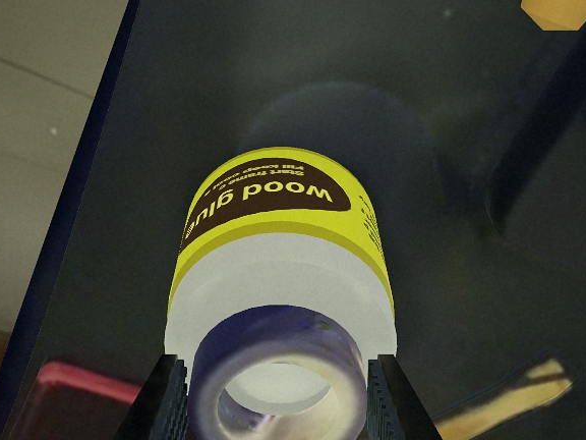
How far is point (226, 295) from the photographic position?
216 millimetres

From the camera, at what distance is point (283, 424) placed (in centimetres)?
23.0

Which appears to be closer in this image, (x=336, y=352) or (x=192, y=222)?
(x=336, y=352)

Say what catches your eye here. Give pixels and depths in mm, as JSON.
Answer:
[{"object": "tape roll", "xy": [320, 352], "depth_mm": 200}, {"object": "yellow glue jar", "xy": [244, 202], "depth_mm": 238}]

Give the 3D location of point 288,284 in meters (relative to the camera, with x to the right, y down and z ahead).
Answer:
(-0.001, 0.020, 0.214)

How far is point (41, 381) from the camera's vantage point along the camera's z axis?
32.3cm

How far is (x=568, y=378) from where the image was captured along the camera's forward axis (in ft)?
1.091

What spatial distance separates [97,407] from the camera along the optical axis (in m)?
0.333

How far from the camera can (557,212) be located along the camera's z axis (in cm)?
27.9

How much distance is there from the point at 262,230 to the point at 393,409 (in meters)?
0.071

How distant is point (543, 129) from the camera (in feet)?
0.856

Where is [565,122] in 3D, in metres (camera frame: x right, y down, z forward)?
(0.099, -0.035, 0.259)

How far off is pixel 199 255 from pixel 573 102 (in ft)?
0.473

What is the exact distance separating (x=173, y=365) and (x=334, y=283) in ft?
0.175

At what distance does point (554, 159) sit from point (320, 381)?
12.2 centimetres

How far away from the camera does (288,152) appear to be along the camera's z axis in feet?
0.874

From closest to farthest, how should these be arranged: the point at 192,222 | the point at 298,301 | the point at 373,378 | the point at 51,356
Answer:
the point at 373,378
the point at 298,301
the point at 192,222
the point at 51,356

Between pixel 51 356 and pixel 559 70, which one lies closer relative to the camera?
pixel 559 70
